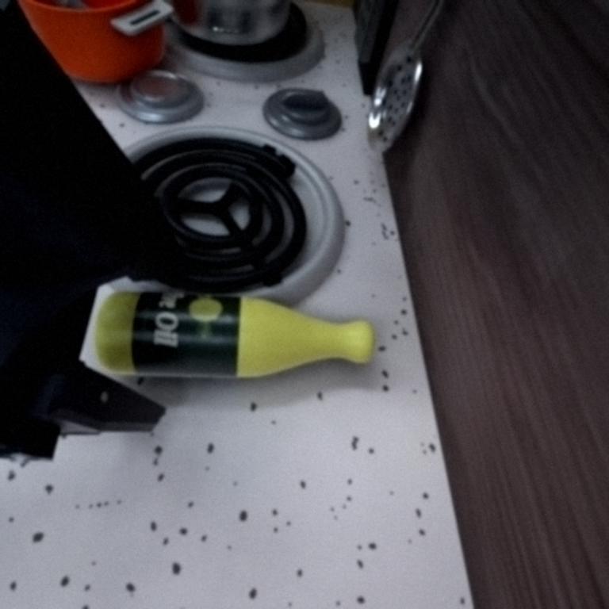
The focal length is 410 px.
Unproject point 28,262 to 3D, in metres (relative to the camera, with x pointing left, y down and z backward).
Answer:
(0.060, -0.009, -0.089)

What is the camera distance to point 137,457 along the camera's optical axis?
0.154 m

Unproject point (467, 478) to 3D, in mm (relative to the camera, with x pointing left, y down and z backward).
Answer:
(-61, 65, -153)

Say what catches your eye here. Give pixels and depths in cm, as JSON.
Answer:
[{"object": "grey slotted utensil", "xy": [377, 10], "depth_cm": 26.4}, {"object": "silver slotted skimmer", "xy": [392, 93], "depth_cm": 23.7}, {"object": "knob", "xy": [308, 121], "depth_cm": 27.1}, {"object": "yellow bottle", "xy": [126, 346], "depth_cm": 14.6}]

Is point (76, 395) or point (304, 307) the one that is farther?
point (304, 307)

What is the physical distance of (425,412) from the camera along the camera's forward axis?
0.181 meters

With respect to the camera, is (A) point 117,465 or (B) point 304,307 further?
(B) point 304,307

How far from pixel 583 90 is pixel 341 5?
14.21 inches

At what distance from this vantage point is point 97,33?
236 millimetres

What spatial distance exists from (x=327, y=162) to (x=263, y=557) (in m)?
0.217

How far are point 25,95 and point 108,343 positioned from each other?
3.68 inches

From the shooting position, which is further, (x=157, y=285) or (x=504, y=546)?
(x=157, y=285)

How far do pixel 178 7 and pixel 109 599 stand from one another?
1.073ft

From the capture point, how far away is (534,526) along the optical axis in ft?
0.385

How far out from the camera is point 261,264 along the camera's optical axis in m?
0.199

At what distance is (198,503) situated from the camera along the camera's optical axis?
0.149 metres

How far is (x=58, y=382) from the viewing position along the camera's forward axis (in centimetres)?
9.8

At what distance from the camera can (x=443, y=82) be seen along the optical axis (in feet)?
0.622
